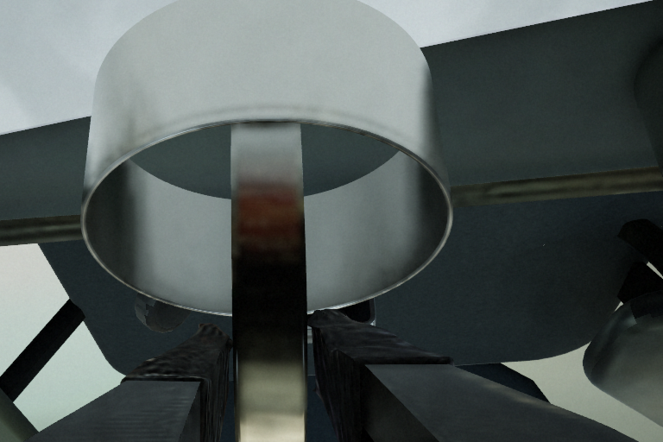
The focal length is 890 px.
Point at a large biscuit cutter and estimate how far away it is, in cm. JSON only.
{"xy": [369, 249], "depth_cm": 20.9}
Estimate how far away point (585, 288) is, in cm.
74.8
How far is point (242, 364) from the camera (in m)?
0.140
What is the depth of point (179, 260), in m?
0.213
